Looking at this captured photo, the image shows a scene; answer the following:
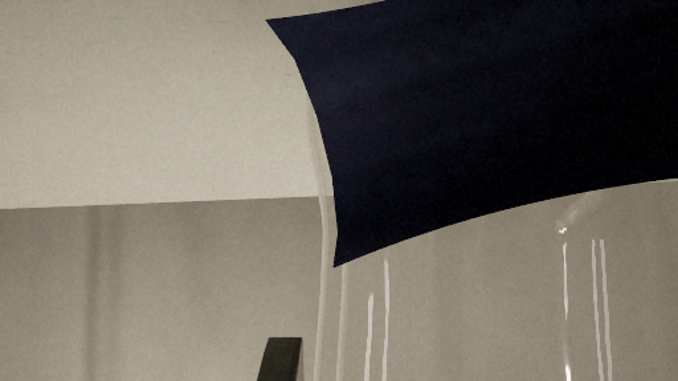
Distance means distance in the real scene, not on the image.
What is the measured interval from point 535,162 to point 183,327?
2.584 feet

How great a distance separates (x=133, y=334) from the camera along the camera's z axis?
2.620 ft

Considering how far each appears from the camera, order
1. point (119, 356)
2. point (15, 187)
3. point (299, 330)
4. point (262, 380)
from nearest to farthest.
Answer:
1. point (262, 380)
2. point (15, 187)
3. point (299, 330)
4. point (119, 356)

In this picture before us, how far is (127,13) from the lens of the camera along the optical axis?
0.480 feet

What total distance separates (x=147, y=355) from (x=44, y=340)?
13.9cm

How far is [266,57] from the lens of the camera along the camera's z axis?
176 mm

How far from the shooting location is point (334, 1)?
140mm

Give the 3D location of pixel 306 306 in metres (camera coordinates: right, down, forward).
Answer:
(-0.031, 0.111, 0.726)

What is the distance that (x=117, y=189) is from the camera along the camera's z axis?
46.3cm

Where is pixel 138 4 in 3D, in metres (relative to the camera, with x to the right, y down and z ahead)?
(-0.037, -0.035, 0.141)

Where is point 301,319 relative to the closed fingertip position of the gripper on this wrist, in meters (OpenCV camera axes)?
(-0.072, 0.088, 0.558)

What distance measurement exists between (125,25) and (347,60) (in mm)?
144

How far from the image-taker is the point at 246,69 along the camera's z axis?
0.186 metres

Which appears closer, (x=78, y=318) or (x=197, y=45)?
(x=197, y=45)

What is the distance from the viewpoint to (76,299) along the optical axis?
0.832 metres

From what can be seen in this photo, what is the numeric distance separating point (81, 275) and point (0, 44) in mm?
709

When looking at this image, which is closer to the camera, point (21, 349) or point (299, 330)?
point (299, 330)

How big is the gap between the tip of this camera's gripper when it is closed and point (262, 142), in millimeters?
150

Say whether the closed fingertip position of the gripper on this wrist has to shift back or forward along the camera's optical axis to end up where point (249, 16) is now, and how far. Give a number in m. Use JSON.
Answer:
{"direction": "back", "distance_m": 0.020}

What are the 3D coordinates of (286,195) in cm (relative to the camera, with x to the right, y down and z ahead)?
(-3.4, 0.3, 49.3)

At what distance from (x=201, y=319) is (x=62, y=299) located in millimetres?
181

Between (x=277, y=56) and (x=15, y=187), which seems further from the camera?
(x=15, y=187)

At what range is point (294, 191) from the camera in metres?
0.468

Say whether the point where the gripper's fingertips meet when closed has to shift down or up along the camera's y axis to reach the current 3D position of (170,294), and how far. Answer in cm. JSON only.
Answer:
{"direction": "down", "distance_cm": 7.2}

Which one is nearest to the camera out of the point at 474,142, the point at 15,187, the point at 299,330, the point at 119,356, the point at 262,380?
the point at 474,142

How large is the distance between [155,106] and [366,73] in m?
0.218

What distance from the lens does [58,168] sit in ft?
1.207
